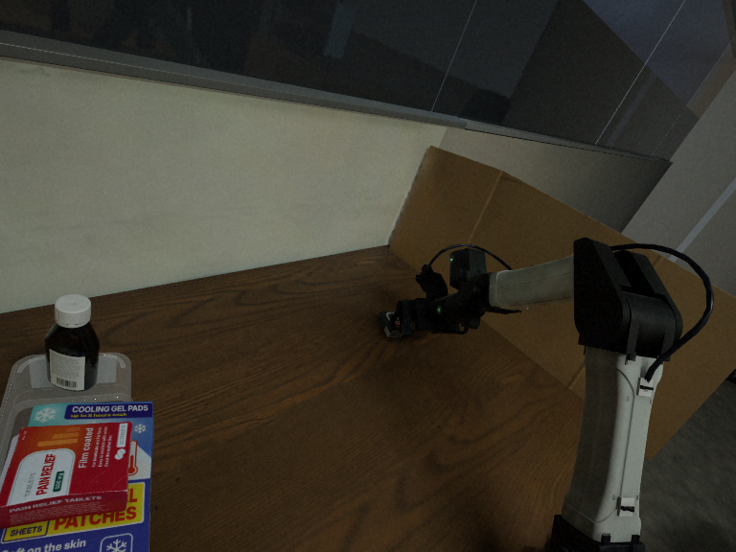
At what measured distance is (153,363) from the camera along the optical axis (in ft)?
2.16

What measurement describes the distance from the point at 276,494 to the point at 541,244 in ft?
2.55

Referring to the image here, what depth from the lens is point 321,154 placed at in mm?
898

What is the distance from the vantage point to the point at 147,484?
0.40 meters

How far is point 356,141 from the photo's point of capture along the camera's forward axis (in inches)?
37.22

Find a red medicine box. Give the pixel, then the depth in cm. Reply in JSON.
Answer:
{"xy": [42, 463], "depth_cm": 34.4}

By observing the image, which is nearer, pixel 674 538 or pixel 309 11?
pixel 309 11

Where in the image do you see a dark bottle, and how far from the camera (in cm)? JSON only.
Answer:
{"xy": [66, 348], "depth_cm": 43.2}

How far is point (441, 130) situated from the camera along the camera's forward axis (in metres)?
1.15

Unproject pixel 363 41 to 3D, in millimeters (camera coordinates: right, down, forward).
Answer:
(-9, -462, 846)

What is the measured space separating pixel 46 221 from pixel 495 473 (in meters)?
0.79

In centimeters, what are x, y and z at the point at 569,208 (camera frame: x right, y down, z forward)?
(44.8, -15.0, 95.3)

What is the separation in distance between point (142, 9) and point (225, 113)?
171 millimetres

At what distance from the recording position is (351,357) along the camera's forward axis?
82.6 cm

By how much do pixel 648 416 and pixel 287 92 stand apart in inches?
27.87

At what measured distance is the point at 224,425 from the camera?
0.61 meters

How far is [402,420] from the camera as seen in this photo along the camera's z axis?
0.74 m

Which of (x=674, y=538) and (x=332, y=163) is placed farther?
(x=674, y=538)

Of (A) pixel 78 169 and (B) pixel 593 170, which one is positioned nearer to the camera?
(A) pixel 78 169
